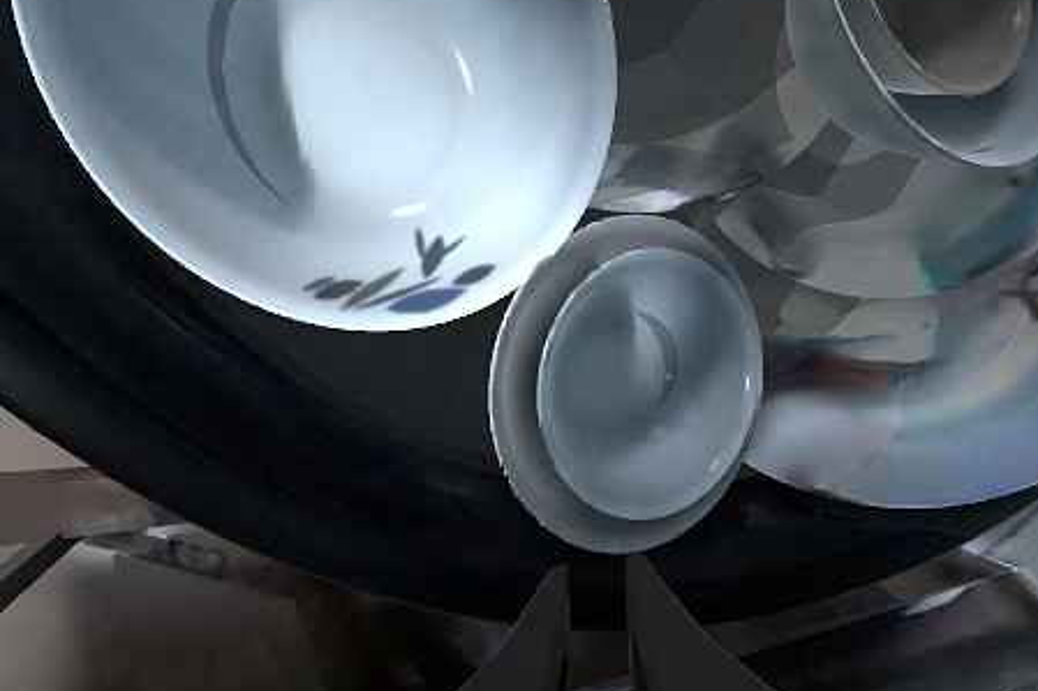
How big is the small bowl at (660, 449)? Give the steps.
Actual size ≈ 10.9 cm
Edge pixels: (647, 250), (647, 519)
Size in pixels = 519 - 250 = 269 px
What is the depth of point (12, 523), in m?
0.858
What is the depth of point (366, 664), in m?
1.176
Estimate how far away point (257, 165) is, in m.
0.196
